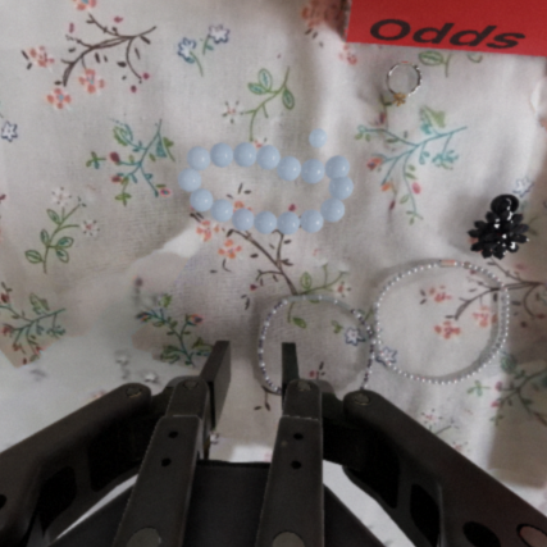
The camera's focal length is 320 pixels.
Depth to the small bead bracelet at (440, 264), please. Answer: Around 6.2 in.
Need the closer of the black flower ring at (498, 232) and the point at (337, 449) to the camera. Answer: The point at (337, 449) is closer to the camera.
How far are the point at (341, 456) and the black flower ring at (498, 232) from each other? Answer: 4.6 in or so.
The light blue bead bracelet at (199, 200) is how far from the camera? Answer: Its depth is about 5.8 in.
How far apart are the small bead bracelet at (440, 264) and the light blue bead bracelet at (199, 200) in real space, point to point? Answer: Best guess: 4.6 in.
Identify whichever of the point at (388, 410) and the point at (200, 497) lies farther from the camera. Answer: The point at (388, 410), by depth.
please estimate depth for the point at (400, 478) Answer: The camera is 3.6 in from the point at (400, 478).
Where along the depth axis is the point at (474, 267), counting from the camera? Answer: Approximately 6.2 in.
